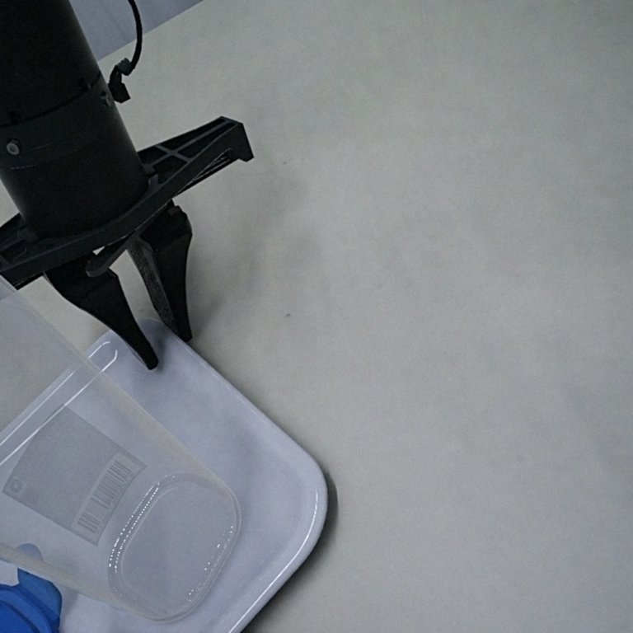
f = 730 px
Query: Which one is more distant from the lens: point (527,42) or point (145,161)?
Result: I think point (527,42).
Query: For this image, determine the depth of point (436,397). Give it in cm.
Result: Maybe 30.1 centimeters.
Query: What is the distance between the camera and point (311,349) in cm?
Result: Estimated at 34.8 centimeters.
